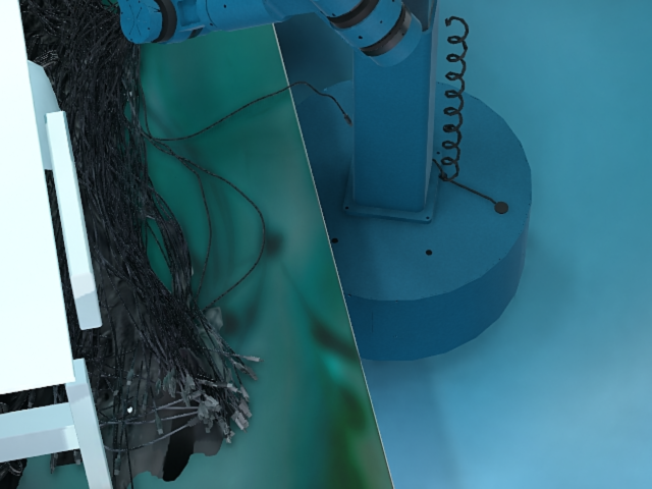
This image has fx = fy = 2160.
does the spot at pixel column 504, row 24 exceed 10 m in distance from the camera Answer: no
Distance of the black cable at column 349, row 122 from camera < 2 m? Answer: no
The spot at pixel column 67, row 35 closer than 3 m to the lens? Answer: no
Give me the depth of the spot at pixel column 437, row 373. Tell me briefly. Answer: Roughly 4.41 m from the viewpoint.
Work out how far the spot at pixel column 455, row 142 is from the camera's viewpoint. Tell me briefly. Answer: About 4.37 m.
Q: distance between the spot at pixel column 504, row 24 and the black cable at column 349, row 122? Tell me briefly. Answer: Straight line: 1.03 m.
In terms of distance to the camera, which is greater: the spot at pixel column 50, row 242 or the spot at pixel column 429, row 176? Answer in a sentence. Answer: The spot at pixel column 429, row 176 is deeper.
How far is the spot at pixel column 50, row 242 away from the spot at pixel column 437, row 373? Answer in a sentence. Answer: I'd say 1.58 m.
